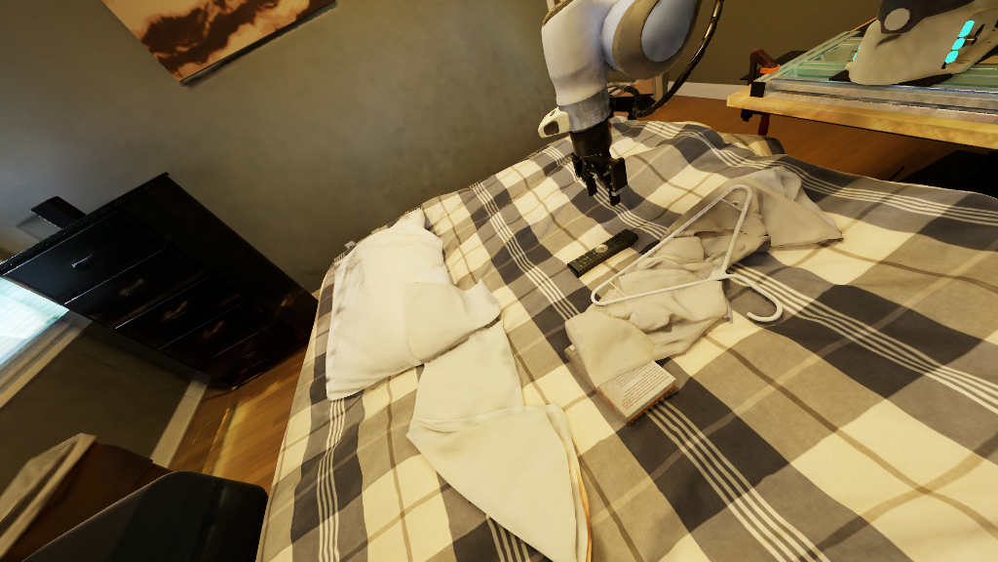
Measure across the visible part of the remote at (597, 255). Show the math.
True size ≈ 18.8 cm
Edge pixels: (572, 271), (634, 233)
Size in the image = √((634 − 572)² + (271 − 233)²) = 73 px
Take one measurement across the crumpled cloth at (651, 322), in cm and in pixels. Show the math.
True size ≈ 28.7 cm
Edge pixels: (578, 352), (723, 293)
Size in the image = √((723 − 578)² + (352 − 293)²) = 157 px
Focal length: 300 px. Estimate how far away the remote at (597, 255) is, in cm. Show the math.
Depth = focal length × true size ÷ size in the image = 300 × 18.8 ÷ 73 = 77.3 cm
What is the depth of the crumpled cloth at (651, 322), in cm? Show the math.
Depth = focal length × true size ÷ size in the image = 300 × 28.7 ÷ 157 = 54.8 cm
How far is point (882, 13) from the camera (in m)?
0.58
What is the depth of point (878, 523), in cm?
32.6
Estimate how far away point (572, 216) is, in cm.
93.0
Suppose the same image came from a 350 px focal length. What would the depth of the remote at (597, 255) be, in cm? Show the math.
Depth = focal length × true size ÷ size in the image = 350 × 18.8 ÷ 73 = 90.1 cm
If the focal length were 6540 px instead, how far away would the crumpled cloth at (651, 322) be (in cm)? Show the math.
Depth = focal length × true size ÷ size in the image = 6540 × 28.7 ÷ 157 = 1195.5 cm
